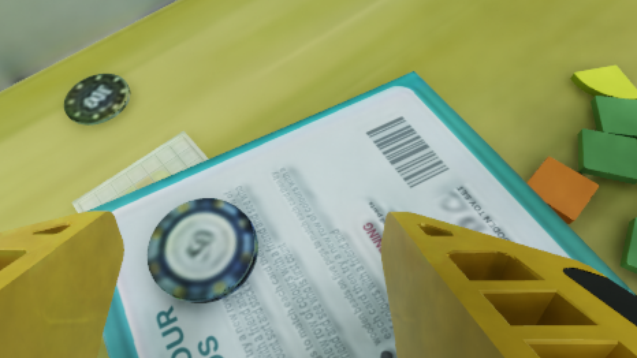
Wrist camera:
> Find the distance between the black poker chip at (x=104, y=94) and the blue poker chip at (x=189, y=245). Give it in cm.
15 centimeters
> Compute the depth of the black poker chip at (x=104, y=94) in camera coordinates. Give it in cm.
24 centimeters
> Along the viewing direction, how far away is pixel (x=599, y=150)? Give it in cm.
22 centimeters
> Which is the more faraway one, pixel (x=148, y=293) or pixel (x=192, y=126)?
pixel (x=192, y=126)
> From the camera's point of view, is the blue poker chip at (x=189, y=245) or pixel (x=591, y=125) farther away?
pixel (x=591, y=125)
